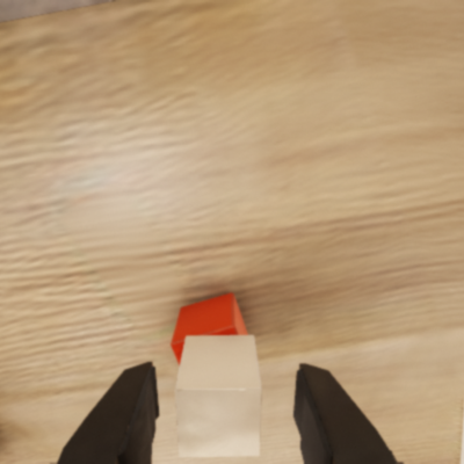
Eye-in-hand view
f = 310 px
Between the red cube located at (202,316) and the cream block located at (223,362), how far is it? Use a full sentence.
From the cream block located at (223,362) to the red cube located at (202,316) it is 3.4 centimeters.
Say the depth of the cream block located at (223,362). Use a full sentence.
From where the picture was taken, the cream block located at (223,362) is about 11.4 centimeters away.
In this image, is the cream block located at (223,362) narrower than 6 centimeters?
Yes.
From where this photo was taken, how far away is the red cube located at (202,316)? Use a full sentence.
The distance from the camera to the red cube located at (202,316) is 14.5 centimeters.
